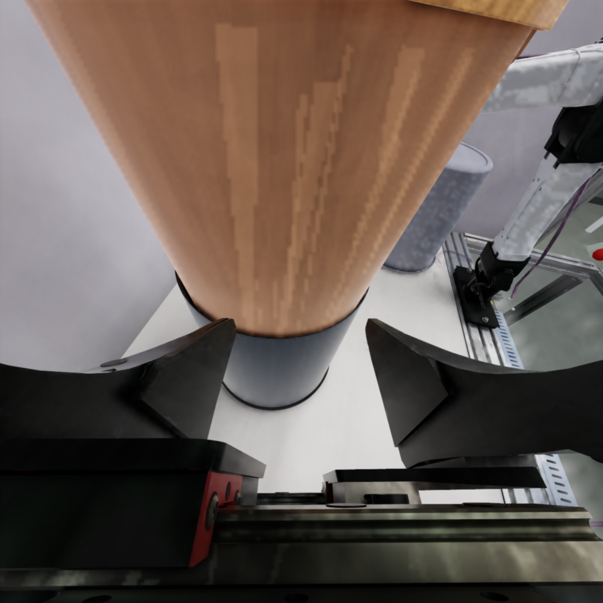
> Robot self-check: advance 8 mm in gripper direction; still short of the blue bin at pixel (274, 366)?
Yes.
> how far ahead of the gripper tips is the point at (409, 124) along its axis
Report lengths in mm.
16 mm.
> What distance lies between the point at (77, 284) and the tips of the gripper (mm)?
429 mm.
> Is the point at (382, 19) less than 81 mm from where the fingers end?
No.
